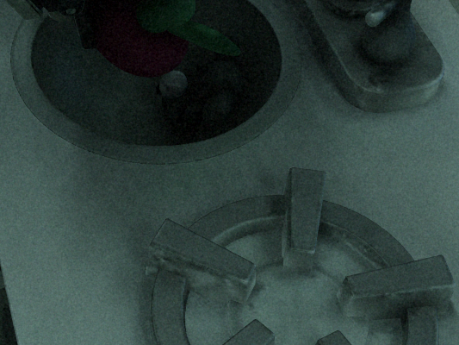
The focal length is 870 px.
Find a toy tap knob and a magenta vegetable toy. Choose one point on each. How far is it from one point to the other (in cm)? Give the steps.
Toy tap knob: at (381, 48), depth ≈ 46.9 cm
Magenta vegetable toy: at (152, 29), depth ≈ 42.6 cm
Gap across the image ≈ 12.2 cm
Depth gap = 46.9 - 42.6 = 4.3 cm
Straight-line distance = sqrt(gap across the image^2 + depth gap^2) = sqrt(12.2^2 + 4.3^2) = 12.9 cm
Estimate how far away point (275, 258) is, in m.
0.419
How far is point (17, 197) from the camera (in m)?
0.435
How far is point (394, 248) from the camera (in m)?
0.416
